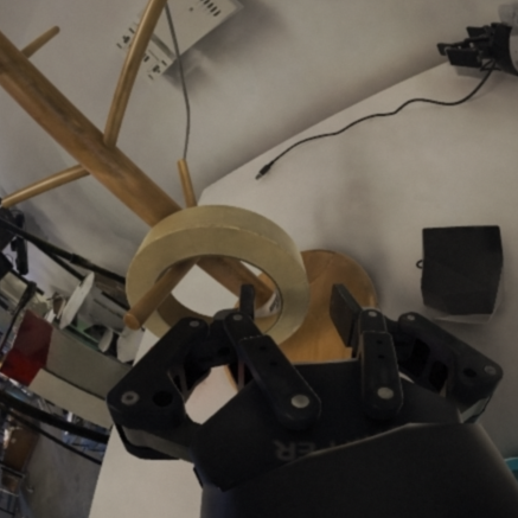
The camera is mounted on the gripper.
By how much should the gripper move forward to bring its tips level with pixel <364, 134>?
About 25.8 centimeters, forward only.
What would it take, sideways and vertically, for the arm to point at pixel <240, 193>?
Adjust 4.2 centimeters left and 3.1 centimeters up.
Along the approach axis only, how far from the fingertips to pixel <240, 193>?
Pixel <240, 193>: 38.2 centimeters.
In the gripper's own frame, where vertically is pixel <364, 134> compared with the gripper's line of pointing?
Nudge it 13.6 centimeters up.
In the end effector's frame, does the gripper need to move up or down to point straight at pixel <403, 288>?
It's down.
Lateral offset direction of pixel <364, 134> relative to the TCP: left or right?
From what I can see, right.
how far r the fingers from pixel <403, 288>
I estimate 10.8 centimeters.
